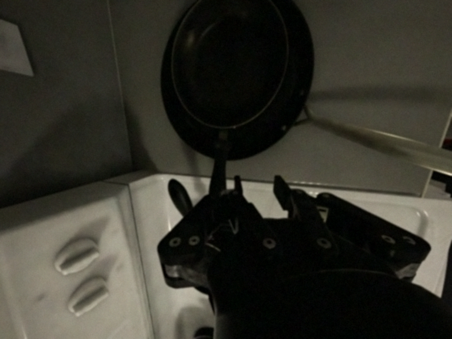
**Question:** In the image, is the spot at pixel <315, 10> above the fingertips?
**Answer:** Yes.

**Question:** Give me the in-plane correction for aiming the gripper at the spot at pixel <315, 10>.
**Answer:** Right by 0.101 meters and up by 0.219 meters.

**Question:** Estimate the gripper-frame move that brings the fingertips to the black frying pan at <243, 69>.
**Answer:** Left by 0.005 meters, up by 0.144 meters and forward by 0.163 meters.

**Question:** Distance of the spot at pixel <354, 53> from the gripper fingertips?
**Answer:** ~0.255 meters.

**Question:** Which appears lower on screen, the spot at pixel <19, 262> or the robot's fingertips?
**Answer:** The spot at pixel <19, 262>.

